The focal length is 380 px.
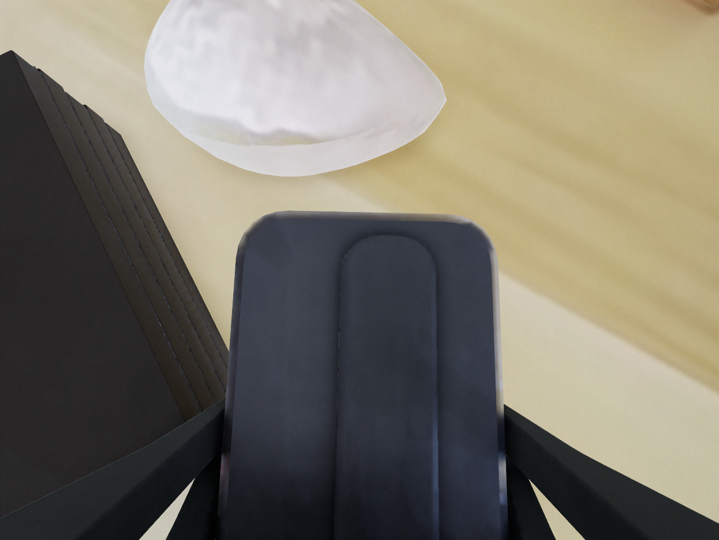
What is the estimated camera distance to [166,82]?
0.157 m

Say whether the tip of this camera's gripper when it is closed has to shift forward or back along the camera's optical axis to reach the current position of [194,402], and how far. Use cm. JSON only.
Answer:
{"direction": "forward", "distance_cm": 2.6}

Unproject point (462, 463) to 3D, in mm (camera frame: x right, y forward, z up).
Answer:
(24, 86, -44)

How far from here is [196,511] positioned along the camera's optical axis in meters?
0.090

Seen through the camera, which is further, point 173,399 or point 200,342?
point 200,342

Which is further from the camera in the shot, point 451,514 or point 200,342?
point 200,342

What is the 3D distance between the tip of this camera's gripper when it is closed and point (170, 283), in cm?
11.4

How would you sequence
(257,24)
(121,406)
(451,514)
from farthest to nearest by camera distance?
(257,24)
(121,406)
(451,514)

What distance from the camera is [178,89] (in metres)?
0.155

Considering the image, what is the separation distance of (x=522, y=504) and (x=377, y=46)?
17.3 centimetres

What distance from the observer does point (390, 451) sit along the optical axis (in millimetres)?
84

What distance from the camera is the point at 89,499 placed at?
5.7cm

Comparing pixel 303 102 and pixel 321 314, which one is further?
pixel 303 102

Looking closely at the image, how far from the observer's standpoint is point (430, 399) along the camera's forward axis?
0.281 ft

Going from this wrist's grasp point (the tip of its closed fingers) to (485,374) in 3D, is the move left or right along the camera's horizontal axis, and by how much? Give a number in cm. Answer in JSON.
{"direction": "right", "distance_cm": 2.9}

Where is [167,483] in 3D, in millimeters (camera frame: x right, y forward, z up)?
(-36, 70, -40)

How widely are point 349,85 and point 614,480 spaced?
0.157m

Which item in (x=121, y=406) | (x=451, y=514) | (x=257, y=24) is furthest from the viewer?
(x=257, y=24)

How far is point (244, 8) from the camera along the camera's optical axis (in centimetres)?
15.2

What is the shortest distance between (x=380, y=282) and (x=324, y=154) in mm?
104

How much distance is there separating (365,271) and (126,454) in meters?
0.105

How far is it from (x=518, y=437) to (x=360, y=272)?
53 mm

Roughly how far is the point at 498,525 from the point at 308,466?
0.045 meters

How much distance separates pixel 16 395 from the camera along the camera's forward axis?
0.128m

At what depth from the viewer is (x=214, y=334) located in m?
0.191

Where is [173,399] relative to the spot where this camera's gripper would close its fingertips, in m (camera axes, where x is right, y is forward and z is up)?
(-0.064, 0.016, -0.001)

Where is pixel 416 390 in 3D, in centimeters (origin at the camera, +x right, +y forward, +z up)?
(1.3, 8.6, -2.7)
